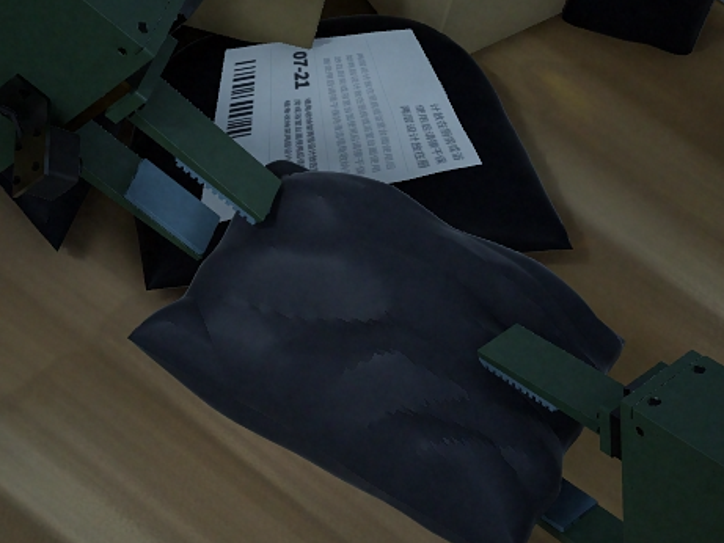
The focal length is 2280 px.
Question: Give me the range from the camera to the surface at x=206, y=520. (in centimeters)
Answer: 113.9 cm

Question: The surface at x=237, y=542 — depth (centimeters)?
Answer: 113.5 cm

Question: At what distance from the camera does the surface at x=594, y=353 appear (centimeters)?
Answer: 101.8 cm

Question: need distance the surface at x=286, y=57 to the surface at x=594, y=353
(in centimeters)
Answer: 31.9 cm

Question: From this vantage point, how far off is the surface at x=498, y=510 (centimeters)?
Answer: 95.4 cm

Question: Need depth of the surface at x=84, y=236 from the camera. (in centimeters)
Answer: 122.1 cm

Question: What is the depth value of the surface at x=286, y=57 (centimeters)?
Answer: 125.6 cm

